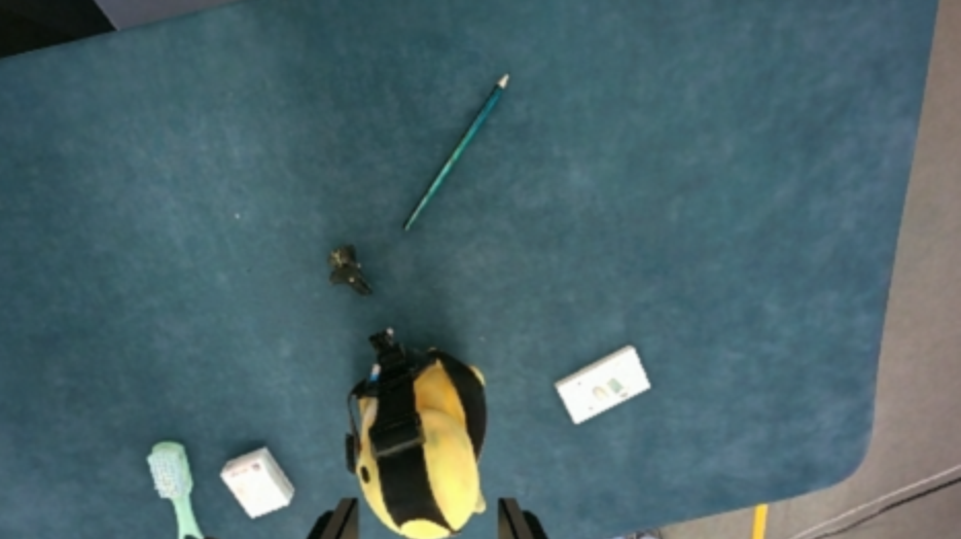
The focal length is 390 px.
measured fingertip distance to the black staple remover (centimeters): 27
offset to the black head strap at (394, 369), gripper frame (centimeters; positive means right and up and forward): -4, 3, 21
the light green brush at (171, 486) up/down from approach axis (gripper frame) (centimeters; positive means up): -12
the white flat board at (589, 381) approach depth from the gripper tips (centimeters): 30
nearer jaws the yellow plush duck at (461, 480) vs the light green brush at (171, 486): yellow plush duck
